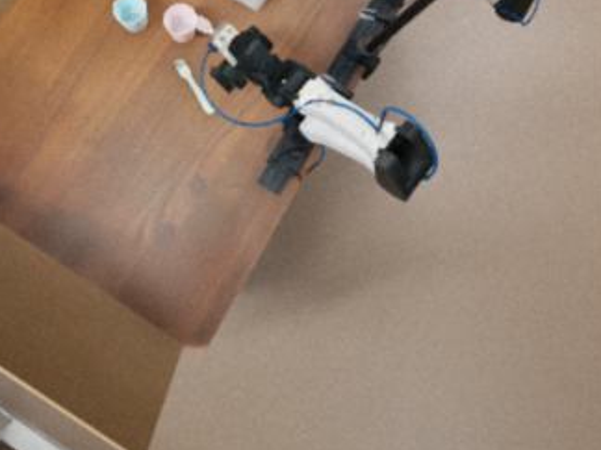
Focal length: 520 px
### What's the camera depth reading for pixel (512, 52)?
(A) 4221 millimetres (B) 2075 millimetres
B

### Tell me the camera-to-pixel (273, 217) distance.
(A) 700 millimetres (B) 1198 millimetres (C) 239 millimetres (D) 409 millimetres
B

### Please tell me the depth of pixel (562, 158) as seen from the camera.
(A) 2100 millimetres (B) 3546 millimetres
A

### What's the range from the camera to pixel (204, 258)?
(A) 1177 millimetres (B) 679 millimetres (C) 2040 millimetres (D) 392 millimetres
A

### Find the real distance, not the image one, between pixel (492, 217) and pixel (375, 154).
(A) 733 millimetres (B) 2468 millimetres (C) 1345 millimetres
C

